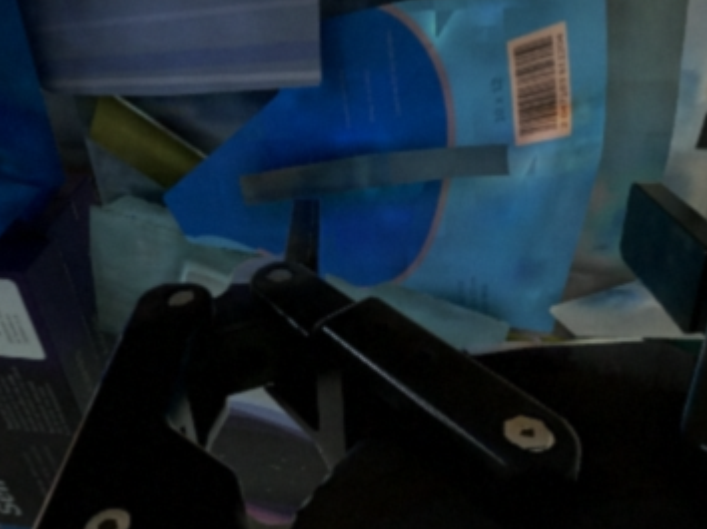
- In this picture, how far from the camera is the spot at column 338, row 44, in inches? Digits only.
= 6.3
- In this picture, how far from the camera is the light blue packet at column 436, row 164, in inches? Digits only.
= 6.7
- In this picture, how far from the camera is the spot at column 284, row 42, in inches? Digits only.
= 6.1
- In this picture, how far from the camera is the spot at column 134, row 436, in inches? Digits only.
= 3.2
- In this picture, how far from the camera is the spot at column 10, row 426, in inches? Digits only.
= 10.1
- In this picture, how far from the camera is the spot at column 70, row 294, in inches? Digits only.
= 9.1
